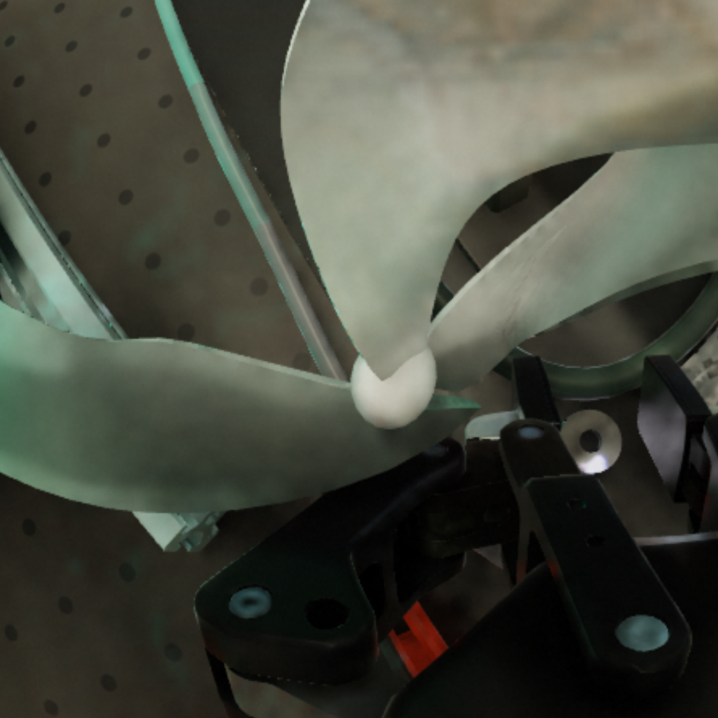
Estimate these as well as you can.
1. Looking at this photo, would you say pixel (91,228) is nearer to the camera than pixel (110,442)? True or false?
False
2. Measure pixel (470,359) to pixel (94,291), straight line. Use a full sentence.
The Euclidean distance from pixel (470,359) to pixel (94,291) measures 0.148 meters.
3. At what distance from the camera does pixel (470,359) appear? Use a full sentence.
The distance between the lens and pixel (470,359) is 0.084 meters.
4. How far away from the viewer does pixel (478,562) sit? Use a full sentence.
Pixel (478,562) has a depth from the camera of 0.164 meters.
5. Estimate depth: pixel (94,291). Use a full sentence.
The z-distance from the camera to pixel (94,291) is 0.196 meters.
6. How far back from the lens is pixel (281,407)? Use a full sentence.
Along the camera's viewing axis, pixel (281,407) is 0.084 meters out.
